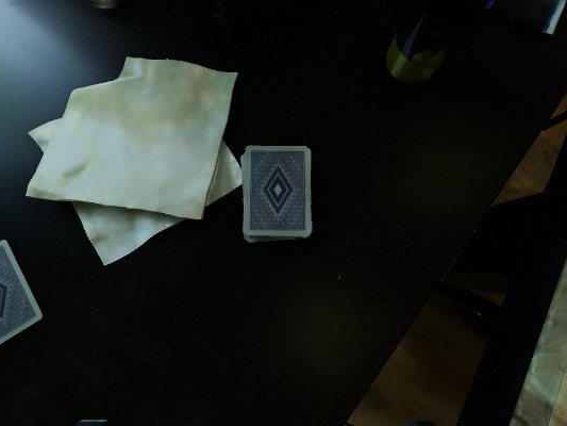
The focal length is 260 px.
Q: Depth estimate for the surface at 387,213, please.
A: It's about 10.4in away.
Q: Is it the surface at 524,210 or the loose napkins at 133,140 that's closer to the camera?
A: It's the loose napkins at 133,140.
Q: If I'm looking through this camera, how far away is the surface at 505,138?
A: That's 10.8in.
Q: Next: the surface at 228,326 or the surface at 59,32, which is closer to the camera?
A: That would be the surface at 228,326.
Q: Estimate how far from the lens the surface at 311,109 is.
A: 11.3in.
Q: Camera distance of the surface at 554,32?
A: Approximately 11.6in.
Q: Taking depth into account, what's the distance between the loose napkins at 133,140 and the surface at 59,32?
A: Roughly 6.8in.
